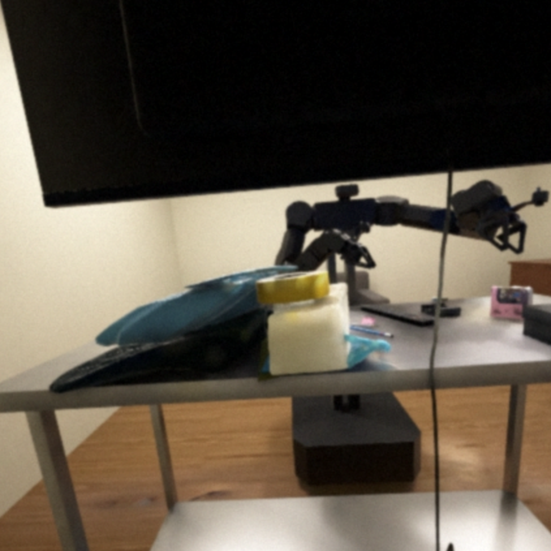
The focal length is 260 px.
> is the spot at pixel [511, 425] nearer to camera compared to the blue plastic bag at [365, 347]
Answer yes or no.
no
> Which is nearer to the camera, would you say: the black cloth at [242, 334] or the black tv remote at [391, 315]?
the black cloth
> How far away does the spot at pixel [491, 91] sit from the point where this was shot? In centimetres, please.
roughly 41.5 centimetres
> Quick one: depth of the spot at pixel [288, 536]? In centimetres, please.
roughly 77.9 centimetres
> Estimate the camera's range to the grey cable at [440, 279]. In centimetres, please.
roughly 40.2 centimetres
